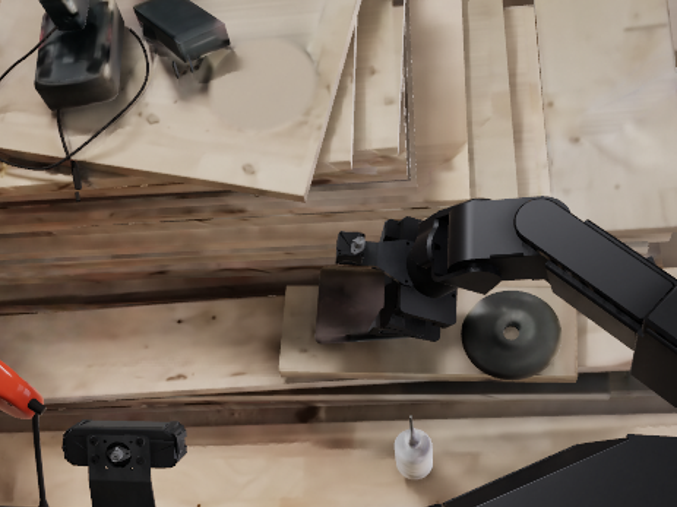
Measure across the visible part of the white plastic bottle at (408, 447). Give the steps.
Physical span ≈ 3.9 cm
Edges: (395, 447), (432, 447)
Span in the image = 432 − 395 = 37 px
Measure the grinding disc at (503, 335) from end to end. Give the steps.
Physical span ≈ 10.4 cm
Edges: (460, 335), (561, 335)
Span in the image = 561 − 460 = 101 px
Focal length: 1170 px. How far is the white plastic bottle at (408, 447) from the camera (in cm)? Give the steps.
Depth = focal length × physical span ÷ span in the image = 1170 × 3.9 ÷ 37 = 123.3 cm
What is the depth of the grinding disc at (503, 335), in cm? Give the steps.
Depth = focal length × physical span ÷ span in the image = 1170 × 10.4 ÷ 101 = 120.5 cm
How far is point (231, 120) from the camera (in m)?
1.188
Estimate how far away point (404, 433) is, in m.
1.250
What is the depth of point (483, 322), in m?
1.255
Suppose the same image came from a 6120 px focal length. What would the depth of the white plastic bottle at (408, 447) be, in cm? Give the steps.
Depth = focal length × physical span ÷ span in the image = 6120 × 3.9 ÷ 37 = 645.1 cm
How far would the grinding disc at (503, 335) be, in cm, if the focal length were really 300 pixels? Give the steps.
Depth = focal length × physical span ÷ span in the image = 300 × 10.4 ÷ 101 = 30.9 cm
